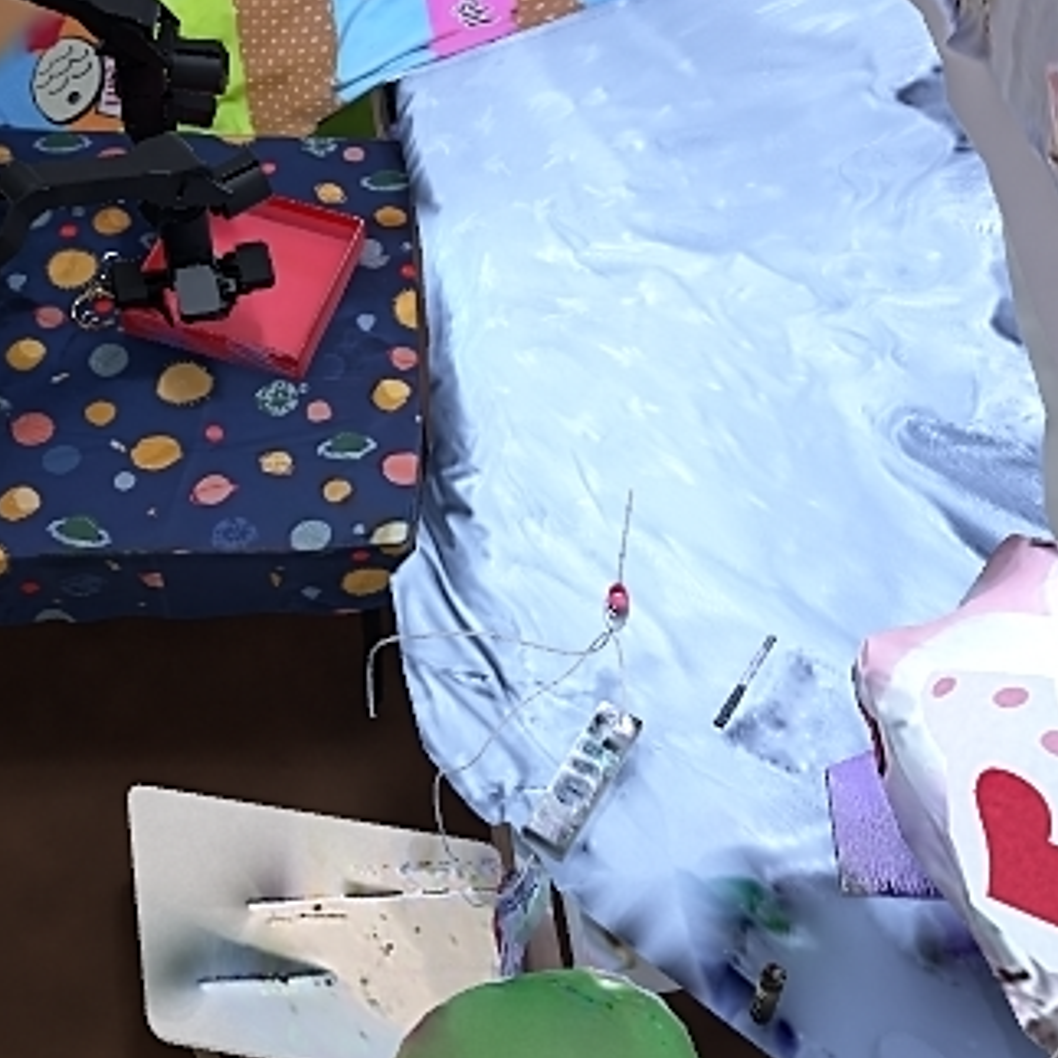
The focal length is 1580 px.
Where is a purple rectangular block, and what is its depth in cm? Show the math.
Pixel: (879, 866)
Edge pixels: (830, 766), (894, 897)
Size in pixels = sqrt((894 - 830)^2 + (897 - 766)^2) = 146 px
Real size ≈ 15.2 cm
Distance from the camera = focal length * real size / size in pixels = 1580 * 15.2 / 146 = 164.5 cm
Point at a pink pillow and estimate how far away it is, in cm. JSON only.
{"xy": [1023, 699], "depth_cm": 162.0}
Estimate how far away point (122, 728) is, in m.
2.271
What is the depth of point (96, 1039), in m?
2.037
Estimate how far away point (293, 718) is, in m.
2.302
